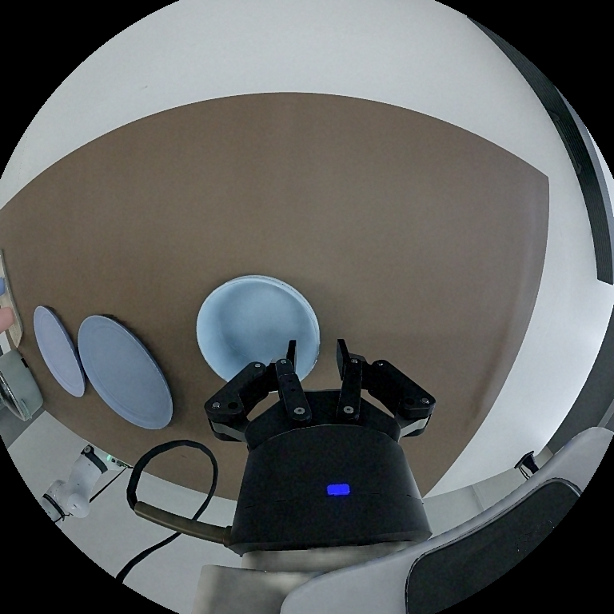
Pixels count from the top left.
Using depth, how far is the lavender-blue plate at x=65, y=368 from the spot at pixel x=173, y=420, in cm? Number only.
33.7
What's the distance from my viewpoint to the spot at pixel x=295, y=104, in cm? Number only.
17.7
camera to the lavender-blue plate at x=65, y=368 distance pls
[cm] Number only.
30.5
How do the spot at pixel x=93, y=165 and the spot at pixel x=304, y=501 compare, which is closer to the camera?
spot at pixel x=304, y=501
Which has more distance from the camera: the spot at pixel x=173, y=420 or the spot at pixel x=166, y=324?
spot at pixel x=173, y=420
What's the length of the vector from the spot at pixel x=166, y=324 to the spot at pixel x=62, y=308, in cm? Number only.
29.1
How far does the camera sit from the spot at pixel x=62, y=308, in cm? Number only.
26.2
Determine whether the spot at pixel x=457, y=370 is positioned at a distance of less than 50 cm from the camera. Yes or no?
Yes.
